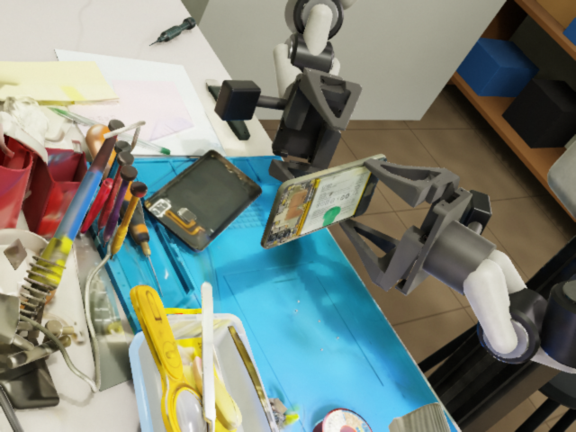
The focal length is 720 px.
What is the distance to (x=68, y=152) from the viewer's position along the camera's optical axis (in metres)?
0.692

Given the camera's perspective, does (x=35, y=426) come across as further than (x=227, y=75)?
No

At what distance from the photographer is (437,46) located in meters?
2.461

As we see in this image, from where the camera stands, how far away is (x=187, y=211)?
80.6cm

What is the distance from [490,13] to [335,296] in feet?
6.273

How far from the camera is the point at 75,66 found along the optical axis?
0.908 metres

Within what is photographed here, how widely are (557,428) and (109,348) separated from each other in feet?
4.105

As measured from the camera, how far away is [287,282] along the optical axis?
2.670 feet

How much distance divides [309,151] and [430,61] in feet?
5.849

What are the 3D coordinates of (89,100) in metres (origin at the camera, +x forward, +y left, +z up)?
(0.865, 0.238, 0.139)

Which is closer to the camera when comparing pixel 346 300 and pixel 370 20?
pixel 346 300

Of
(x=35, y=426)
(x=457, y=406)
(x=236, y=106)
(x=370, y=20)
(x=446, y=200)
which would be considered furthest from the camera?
(x=370, y=20)

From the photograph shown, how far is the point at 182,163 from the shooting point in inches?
34.43

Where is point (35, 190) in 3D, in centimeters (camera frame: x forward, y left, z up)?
(68.6, 24.0, 2.4)

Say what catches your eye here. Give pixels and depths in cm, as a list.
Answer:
- opened black phone (290, 221): 66.9 cm
- yellow magnifier (145, 300): 61.5 cm
- blue soldering iron (70, 223): 60.0 cm
- purple screwdriver (128, 170): 64.8 cm
- black phone back cover (222, 184): 87.2 cm
- white paper sheet (201, 141): 92.0 cm

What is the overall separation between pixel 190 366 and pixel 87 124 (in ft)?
1.119

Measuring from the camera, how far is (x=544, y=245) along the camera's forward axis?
8.359 ft

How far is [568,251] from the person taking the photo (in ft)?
3.149
